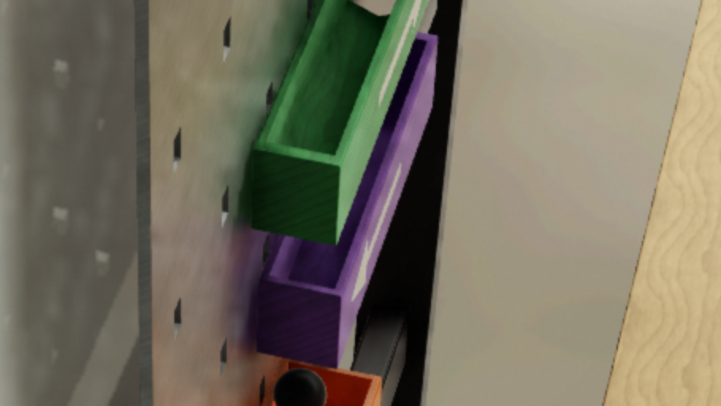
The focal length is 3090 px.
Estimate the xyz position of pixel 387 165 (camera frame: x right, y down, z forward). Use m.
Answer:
(0.009, -0.013, 1.044)

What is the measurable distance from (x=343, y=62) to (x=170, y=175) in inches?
7.26

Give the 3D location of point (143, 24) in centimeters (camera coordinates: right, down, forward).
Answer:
(-5.6, -4.6, 79.1)

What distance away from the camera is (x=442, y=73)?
62.19 inches

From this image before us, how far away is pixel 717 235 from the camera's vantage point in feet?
3.946

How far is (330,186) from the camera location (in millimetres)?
951

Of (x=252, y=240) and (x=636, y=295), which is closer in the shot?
(x=252, y=240)

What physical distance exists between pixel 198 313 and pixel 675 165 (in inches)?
14.06

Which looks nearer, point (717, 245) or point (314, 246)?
point (314, 246)

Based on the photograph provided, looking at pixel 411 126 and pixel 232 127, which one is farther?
pixel 411 126

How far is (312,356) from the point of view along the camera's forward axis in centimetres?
101.7

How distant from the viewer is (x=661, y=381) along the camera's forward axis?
1.143m

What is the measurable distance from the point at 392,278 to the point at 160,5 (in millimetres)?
891

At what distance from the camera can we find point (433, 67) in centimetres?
110.0

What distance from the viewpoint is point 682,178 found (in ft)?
4.024

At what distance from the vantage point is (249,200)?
967mm

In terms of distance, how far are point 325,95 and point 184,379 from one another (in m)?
0.129
